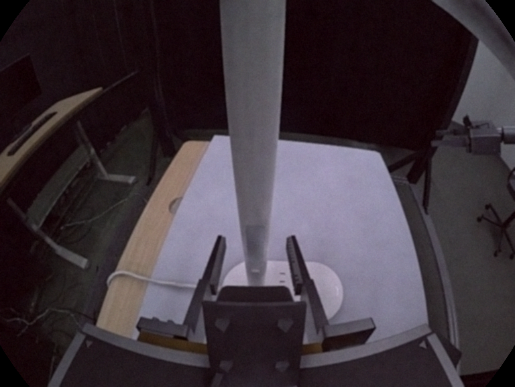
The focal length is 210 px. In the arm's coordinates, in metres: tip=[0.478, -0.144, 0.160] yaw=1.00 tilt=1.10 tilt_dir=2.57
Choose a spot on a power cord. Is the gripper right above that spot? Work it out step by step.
Power cord: pixel (182, 285)
Where the gripper would land: (256, 292)
Gap right in the picture ~ -0.115 m
Gap up in the picture ~ 0.001 m
Picture right, in the arm's axes = (cos(yaw), sin(yaw)) = (cos(1.00), sin(1.00)) = (0.540, 0.841)
Picture up, in the arm's axes = (-sin(yaw), cos(yaw)) = (-0.841, 0.540)
Move = gap right * picture right + gap up * picture up = -0.115 * (0.540, 0.841) + 0.001 * (-0.841, 0.540) = (-0.063, -0.096) m
Goal = tip + move = (0.478, -0.144) + (-0.063, -0.096) = (0.415, -0.240) m
Length of the move = sqrt((-0.063)**2 + (-0.096)**2) = 0.115 m
Lined up (within 0.02 m)? 0.115 >= 0.02, so no
